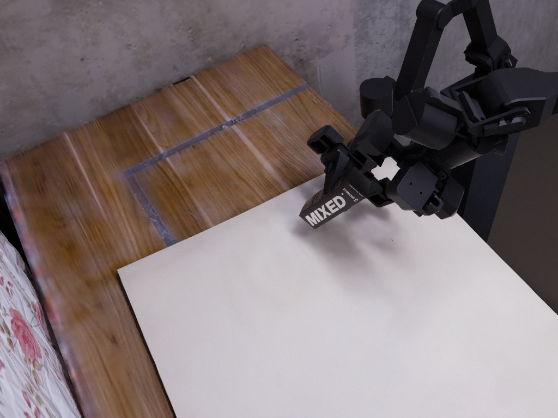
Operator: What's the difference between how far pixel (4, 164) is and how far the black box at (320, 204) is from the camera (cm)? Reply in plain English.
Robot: Relative to the camera, pixel (4, 164) is deeper than the black box at (320, 204) by 34.2 centimetres.
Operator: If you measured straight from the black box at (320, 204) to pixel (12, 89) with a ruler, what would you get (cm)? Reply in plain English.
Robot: The 3D distance between the black box at (320, 204) and pixel (12, 89) comes to 75.5 centimetres.
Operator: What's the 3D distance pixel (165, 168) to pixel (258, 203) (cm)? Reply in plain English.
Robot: A string stretched from pixel (165, 168) to pixel (258, 203) would measure 24.2 centimetres.
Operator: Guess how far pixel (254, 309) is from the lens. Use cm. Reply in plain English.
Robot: Pixel (254, 309) appears at a camera distance of 96.9 centimetres.
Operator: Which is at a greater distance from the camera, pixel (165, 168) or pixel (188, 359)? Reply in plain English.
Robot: Looking at pixel (165, 168) and pixel (188, 359), the one further back is pixel (165, 168).
